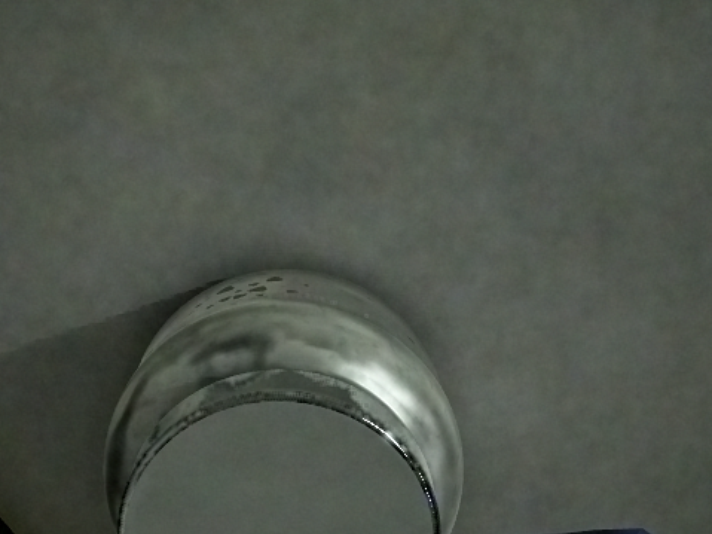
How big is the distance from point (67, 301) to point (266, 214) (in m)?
0.054

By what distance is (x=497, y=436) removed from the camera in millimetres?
268

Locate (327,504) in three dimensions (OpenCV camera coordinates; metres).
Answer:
(-0.005, 0.046, 0.201)

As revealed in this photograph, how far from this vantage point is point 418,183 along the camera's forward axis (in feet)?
0.817

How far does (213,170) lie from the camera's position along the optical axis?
0.808 ft

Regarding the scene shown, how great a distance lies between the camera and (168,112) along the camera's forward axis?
9.53 inches

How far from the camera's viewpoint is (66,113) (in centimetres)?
24.1

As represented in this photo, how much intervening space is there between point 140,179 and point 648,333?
13.1 cm

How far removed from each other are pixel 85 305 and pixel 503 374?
105mm

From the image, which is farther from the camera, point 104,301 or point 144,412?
point 104,301

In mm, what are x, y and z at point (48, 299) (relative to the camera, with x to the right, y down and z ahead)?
(-75, 8, 253)

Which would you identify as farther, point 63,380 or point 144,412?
point 63,380

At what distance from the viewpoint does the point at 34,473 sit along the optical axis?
0.872 ft

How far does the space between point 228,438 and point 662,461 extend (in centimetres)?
12.9

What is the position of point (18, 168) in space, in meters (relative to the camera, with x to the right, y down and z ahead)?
(-0.080, -0.023, 0.244)

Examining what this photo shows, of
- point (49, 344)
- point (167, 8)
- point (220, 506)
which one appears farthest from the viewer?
point (49, 344)

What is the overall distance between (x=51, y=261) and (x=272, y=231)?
0.054 metres

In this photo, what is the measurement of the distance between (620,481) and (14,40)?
0.185 metres

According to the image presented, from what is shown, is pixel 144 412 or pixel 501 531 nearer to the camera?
pixel 144 412

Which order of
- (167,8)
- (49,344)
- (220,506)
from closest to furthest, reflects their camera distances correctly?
(220,506) → (167,8) → (49,344)

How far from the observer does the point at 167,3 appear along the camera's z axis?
0.236 metres

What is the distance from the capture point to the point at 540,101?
0.245 m

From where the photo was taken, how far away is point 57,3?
0.235m
